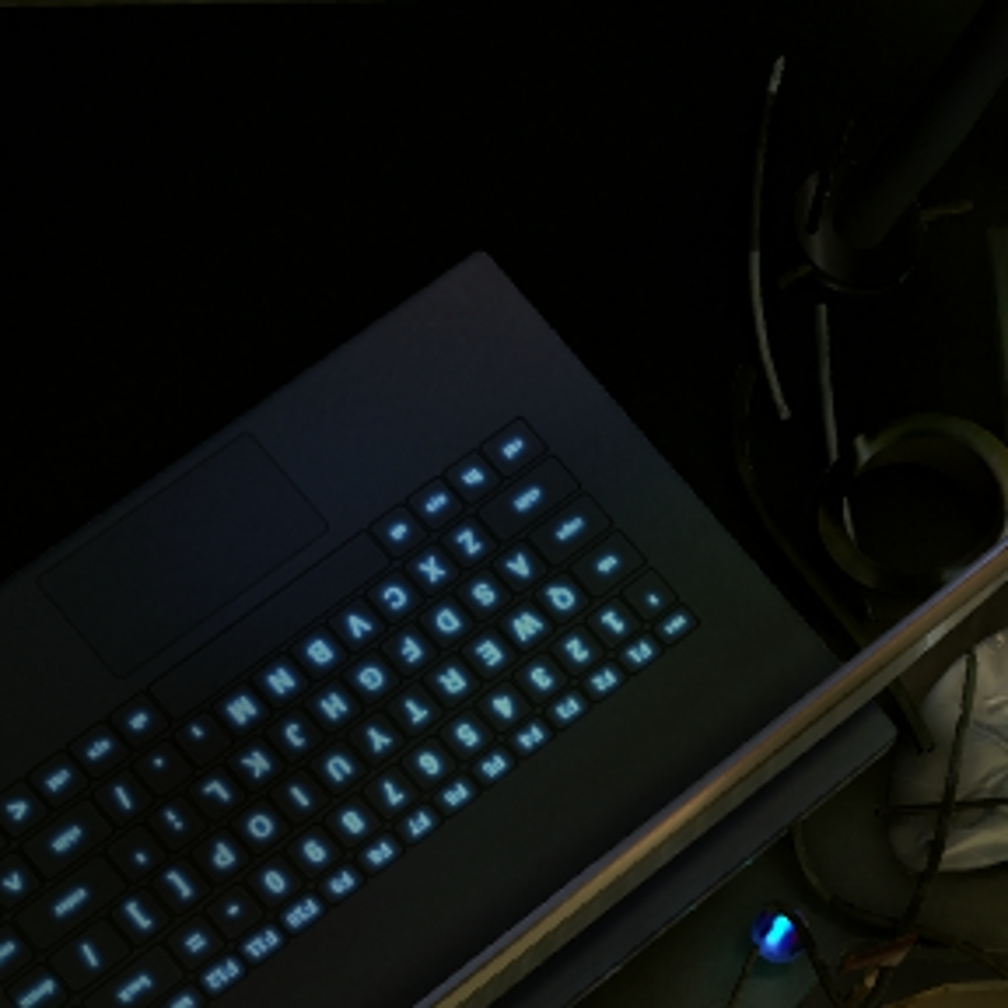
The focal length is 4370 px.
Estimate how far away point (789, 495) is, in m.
2.136
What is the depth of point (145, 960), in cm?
193.2
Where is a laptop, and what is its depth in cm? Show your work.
Location: (365, 575)
Opposite edges: (248, 412), (631, 958)
Apparent size = sqrt((631 - 248)**2 + (958 - 412)**2) = 667 px
Physical size ~ 31.3 cm
Distance = focal length * physical size / apparent size = 4370 * 31.3 / 667 = 205.1 cm
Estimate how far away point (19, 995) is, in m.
1.912
